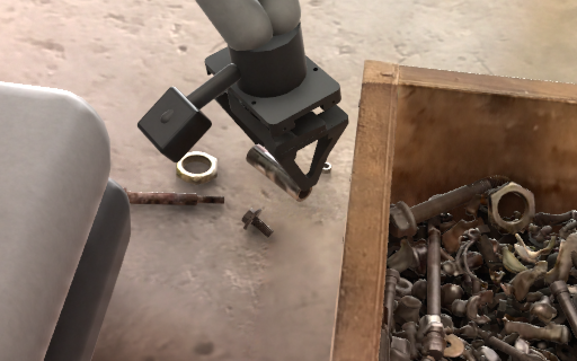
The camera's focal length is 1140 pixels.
Out of the large hex nut at (513, 229) and the short dark bolt at (263, 227), which one is the farther away? Tell me briefly. I'd go with the short dark bolt.
Out of the large ring nut at (213, 167) and the surface at (539, 45), which one is the farther away? Tell me briefly. I'd go with the surface at (539, 45).
Out of the surface at (168, 141) and the surface at (411, 15), which one is the farther away? Tell me briefly. I'd go with the surface at (411, 15).
Out of the surface at (264, 254) and the surface at (11, 237), which one is the farther away? Tell me briefly. I'd go with the surface at (264, 254).
Out of the surface at (295, 37) and the surface at (573, 19), which one is the farther away? Tell me briefly. I'd go with the surface at (573, 19).
what's the real distance the short dark bolt at (263, 227) to the large hex nut at (513, 229)
[cm] Tell me briefly. approx 22.0 cm
